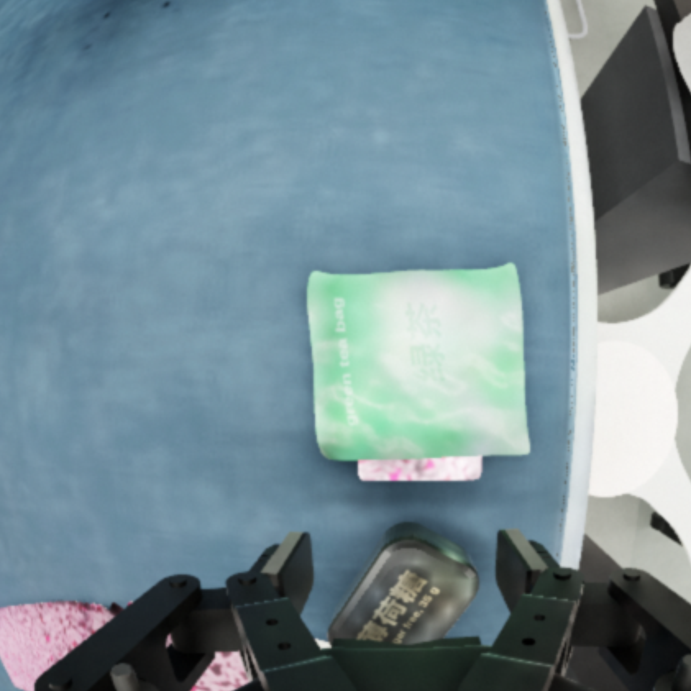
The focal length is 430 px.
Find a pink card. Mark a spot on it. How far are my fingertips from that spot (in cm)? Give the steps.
Where the fingertips would meet: pixel (404, 557), depth ≈ 14.6 cm
Pink card: pixel (422, 470), depth ≈ 19.4 cm
Ahead = object depth - fingertip depth = 19.4 - 14.6 = 4.8 cm
Right of the fingertips ≈ 0.8 cm
Down from the fingertips ≈ -2.4 cm
Distance = √(ahead² + right² + down²) = √(4.8² + 0.8² + (-2.4)²) = 5.4 cm
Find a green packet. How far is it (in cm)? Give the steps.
Pixel: (412, 348)
Edges: (313, 367), (523, 357)
Size in the image = √((523 - 313)² + (367 - 357)²) = 210 px
Actual size ≈ 9.4 cm
Distance from the camera = focal length × actual size / size in the image = 430 × 9.4 / 210 = 19.2 cm
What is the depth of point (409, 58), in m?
0.182
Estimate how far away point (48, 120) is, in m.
0.178
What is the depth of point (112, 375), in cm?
19.1
